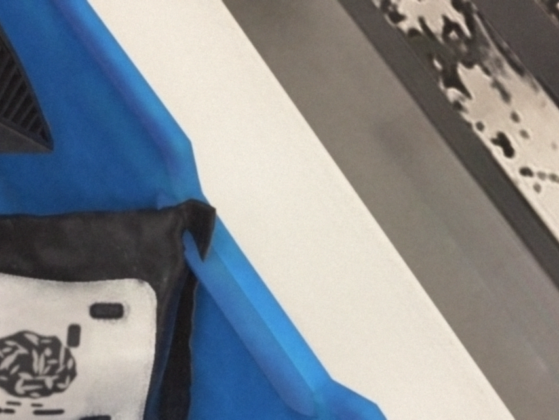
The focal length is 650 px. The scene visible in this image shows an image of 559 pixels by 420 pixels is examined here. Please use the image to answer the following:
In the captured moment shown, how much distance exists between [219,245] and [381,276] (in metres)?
0.132

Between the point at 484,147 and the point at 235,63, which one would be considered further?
the point at 484,147

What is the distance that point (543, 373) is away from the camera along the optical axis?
1366mm

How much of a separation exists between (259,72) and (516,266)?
1298mm

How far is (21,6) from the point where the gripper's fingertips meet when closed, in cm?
9.7

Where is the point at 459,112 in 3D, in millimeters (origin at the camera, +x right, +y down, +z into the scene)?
(467, -253, 1693)

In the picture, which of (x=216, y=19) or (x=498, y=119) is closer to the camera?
(x=216, y=19)

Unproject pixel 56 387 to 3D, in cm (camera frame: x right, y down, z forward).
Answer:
(-5.9, 4.7, 17.1)

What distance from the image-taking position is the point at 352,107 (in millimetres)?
1523

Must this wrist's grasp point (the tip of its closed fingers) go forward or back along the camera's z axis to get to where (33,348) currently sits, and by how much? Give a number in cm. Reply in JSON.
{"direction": "back", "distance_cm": 1.9}

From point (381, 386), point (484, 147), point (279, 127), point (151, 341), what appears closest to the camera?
point (151, 341)

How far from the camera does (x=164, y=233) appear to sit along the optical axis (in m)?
0.185

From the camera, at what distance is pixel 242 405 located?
195 millimetres

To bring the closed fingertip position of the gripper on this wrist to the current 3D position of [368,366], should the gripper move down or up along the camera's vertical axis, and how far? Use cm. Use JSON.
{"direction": "down", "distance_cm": 3.9}

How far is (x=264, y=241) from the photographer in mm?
286

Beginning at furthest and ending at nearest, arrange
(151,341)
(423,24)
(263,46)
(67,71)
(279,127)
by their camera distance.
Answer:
(423,24), (263,46), (279,127), (67,71), (151,341)

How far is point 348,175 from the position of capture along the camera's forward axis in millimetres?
1408

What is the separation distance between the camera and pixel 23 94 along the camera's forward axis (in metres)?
0.162

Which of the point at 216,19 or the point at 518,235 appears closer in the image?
the point at 216,19

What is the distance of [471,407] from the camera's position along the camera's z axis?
289 millimetres

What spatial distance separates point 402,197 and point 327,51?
41.5 centimetres

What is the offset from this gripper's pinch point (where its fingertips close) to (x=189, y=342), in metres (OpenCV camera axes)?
(0.046, 0.012, 0.009)

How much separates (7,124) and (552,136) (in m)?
1.875

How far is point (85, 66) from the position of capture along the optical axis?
0.649 ft

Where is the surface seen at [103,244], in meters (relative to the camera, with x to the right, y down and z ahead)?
(-0.050, 0.010, 0.183)

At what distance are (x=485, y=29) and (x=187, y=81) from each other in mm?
1835

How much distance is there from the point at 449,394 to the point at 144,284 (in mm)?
167
